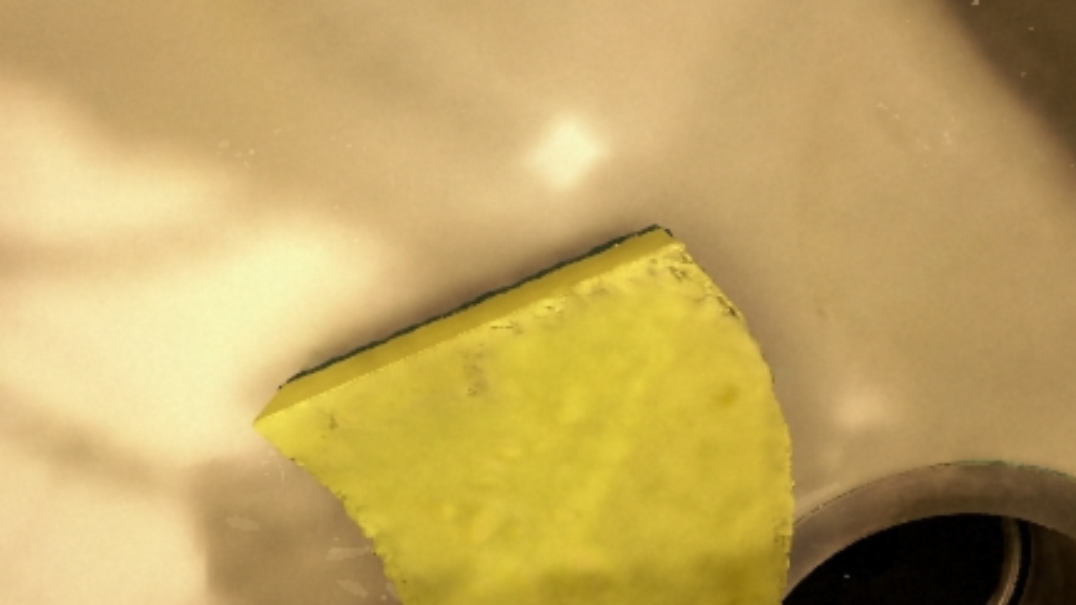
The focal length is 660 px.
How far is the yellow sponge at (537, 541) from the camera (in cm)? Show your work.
Actual span ≈ 6.8 cm
Edge pixels: (400, 599), (789, 437)
Span in pixels = √((789 − 400)² + (599 − 437)²) = 421 px
Depth = focal length × actual span / span in pixels = 660 × 6.8 / 421 = 10.7 cm
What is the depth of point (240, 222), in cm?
11.1
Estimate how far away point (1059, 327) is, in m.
0.126
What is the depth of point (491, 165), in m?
0.111
